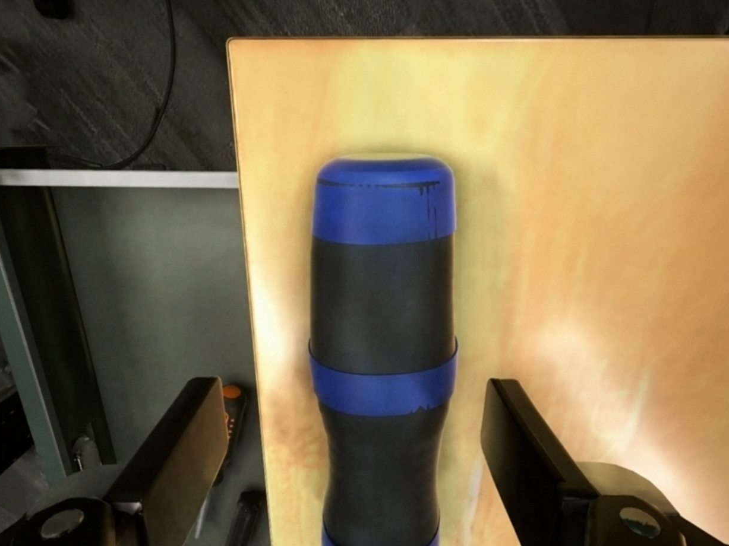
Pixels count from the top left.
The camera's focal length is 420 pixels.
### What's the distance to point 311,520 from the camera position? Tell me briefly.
Point 311,520 sits about 149 millimetres away.

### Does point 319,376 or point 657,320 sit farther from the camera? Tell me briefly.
Looks like point 657,320.

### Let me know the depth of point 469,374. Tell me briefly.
I'd estimate 128 millimetres.

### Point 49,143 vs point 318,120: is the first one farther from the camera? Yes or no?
Yes.

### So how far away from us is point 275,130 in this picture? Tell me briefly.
Close to 107 millimetres.

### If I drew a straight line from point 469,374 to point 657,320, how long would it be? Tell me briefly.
56 millimetres

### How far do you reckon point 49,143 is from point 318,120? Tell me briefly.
About 1157 millimetres, straight-line.

